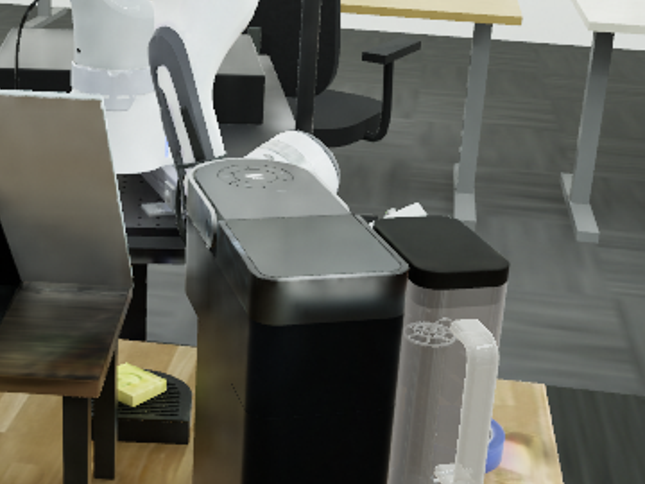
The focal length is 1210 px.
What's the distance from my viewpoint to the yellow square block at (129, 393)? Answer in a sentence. The yellow square block at (129, 393) sits 48.6 inches from the camera.
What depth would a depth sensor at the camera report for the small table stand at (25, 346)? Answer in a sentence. The z-distance from the camera to the small table stand at (25, 346) is 38.5 inches.
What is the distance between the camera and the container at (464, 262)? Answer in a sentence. The distance from the camera to the container at (464, 262) comes out to 36.0 inches.
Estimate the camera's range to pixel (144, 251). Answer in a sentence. The depth of pixel (144, 251) is 60.9 inches.
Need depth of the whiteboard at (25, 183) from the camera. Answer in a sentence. From the viewpoint of this photo, the whiteboard at (25, 183) is 36.7 inches away.
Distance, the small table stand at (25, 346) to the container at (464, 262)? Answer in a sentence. Between the small table stand at (25, 346) and the container at (464, 262), the distance is 14.2 inches.
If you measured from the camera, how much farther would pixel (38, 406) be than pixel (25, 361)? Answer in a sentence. The depth of pixel (38, 406) exceeds that of pixel (25, 361) by 13.0 inches.
